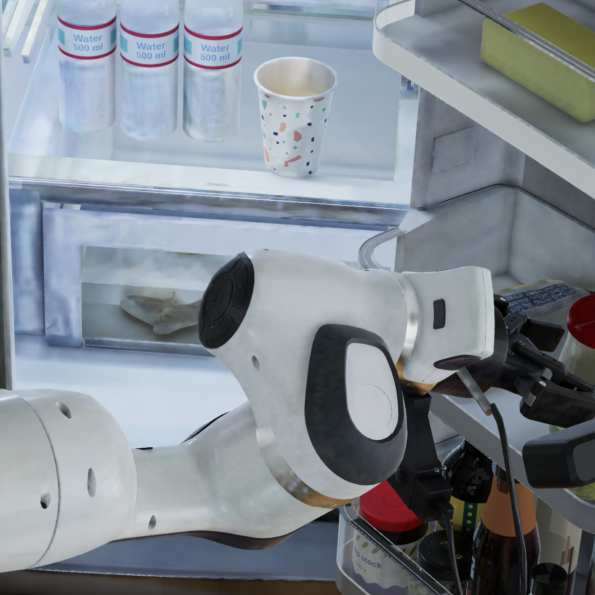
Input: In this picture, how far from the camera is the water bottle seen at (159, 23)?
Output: about 2.3 m
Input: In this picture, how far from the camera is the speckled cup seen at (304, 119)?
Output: about 2.3 m
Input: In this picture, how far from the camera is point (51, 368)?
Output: about 2.4 m
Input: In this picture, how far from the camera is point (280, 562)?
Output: about 2.2 m
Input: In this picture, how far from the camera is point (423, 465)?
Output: about 1.6 m
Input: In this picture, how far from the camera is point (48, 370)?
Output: about 2.4 m
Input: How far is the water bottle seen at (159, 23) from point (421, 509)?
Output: about 0.9 m
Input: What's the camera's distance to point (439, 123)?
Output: about 1.9 m
